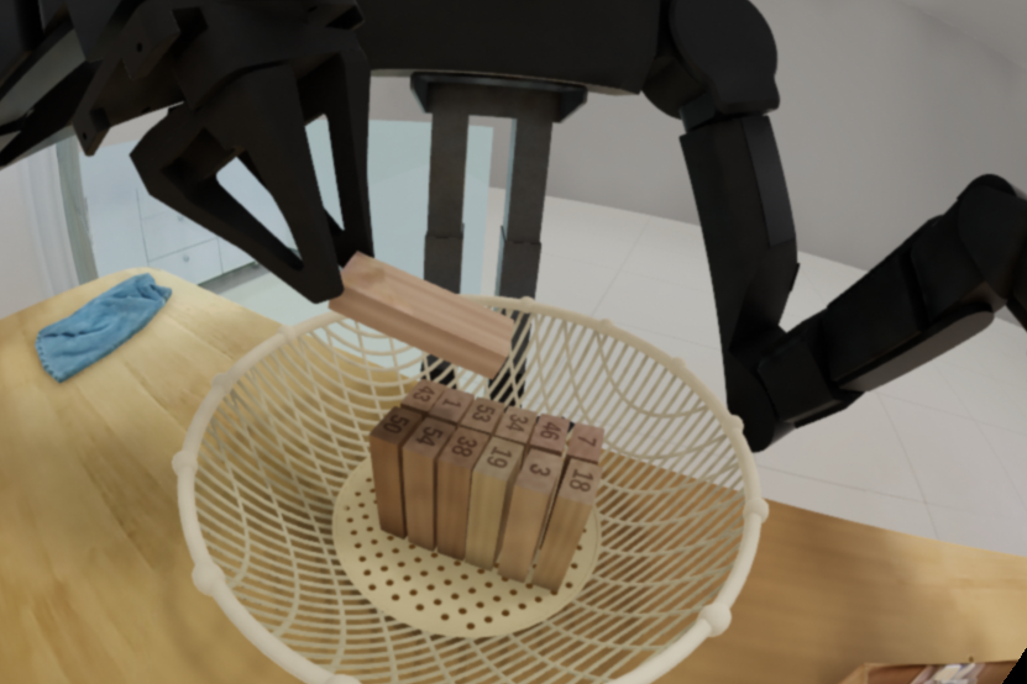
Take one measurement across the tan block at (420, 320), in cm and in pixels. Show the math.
Real span: about 2.5 cm
Endpoints: (410, 345), (436, 285)
Apparent span = sqrt((436 - 410)^2 + (345 - 285)^2) = 65 px
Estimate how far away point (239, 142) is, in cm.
10.4
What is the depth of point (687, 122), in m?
0.372
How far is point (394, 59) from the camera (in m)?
0.323
